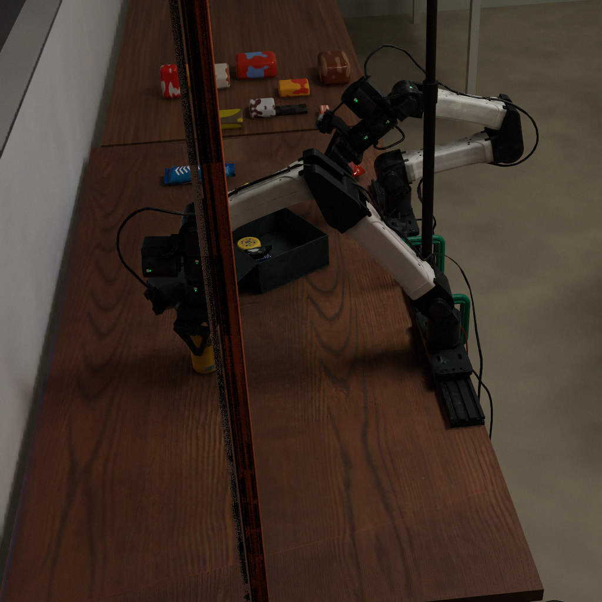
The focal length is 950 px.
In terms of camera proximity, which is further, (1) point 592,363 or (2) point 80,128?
(1) point 592,363

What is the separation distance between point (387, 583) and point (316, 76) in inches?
76.92

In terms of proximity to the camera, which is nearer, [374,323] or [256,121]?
[374,323]

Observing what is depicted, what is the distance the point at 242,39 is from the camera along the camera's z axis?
3.297 meters

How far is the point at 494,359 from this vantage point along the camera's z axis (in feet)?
9.748

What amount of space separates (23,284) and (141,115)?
1091mm

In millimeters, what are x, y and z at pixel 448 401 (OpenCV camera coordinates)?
(260, 178, 1676)

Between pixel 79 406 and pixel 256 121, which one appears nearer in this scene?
pixel 79 406

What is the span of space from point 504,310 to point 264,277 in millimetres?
1410

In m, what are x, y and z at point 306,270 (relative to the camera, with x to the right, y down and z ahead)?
(0.012, -0.066, 2.064)

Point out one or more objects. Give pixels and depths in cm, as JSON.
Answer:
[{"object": "blue cookie pack", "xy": [180, 173], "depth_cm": 242.3}, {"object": "small white brown block", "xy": [260, 111], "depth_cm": 273.0}, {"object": "red blue block", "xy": [259, 65], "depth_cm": 295.9}]

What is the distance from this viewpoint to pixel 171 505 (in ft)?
5.023

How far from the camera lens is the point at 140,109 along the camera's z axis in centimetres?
284.1

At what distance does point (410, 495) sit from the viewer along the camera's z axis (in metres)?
1.525

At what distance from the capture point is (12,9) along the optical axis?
2388 millimetres

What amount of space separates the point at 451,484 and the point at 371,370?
32.1 centimetres

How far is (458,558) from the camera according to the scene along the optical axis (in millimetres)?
1417

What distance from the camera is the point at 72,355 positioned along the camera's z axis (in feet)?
6.129
